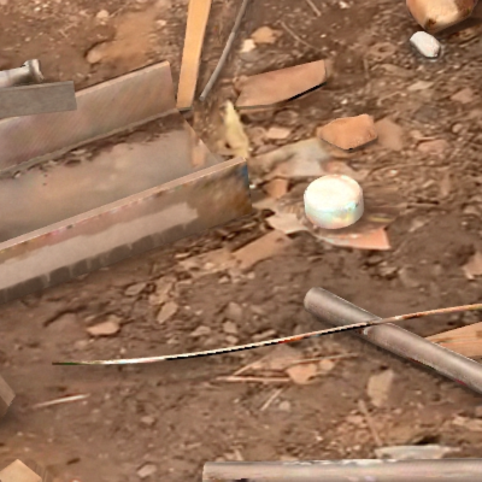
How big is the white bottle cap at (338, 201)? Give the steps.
True span ≈ 3.5 cm
Edges: (305, 201), (363, 201)
Apparent span = 363 - 305 = 58 px
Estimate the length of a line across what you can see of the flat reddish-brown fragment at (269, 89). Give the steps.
True span ≈ 5.7 cm
Edges: (238, 97), (326, 77)
Apparent span = sqrt((326 - 238)^2 + (97 - 77)^2) = 90 px
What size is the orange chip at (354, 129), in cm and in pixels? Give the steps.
True span ≈ 3.1 cm
Edges: (326, 140), (373, 123)
Apparent span = sqrt((373 - 326)^2 + (140 - 123)^2) = 50 px
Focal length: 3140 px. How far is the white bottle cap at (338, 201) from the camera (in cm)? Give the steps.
Distance from the camera = focal length * true span / apparent span = 3140 * 3.5 / 58 = 189.5 cm
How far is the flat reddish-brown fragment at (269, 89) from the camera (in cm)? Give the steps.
Distance from the camera = focal length * true span / apparent span = 3140 * 5.7 / 90 = 198.9 cm
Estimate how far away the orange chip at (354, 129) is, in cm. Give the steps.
Distance from the camera = focal length * true span / apparent span = 3140 * 3.1 / 50 = 194.7 cm
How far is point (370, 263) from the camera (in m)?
1.836
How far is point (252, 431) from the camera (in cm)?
173.8
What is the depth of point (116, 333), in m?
1.817
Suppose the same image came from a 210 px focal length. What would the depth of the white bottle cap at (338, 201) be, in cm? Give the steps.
Distance from the camera = focal length * true span / apparent span = 210 * 3.5 / 58 = 12.7 cm
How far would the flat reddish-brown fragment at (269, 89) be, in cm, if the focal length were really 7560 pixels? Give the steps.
Distance from the camera = focal length * true span / apparent span = 7560 * 5.7 / 90 = 478.8 cm
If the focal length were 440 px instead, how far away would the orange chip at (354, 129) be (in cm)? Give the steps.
Distance from the camera = focal length * true span / apparent span = 440 * 3.1 / 50 = 27.3 cm
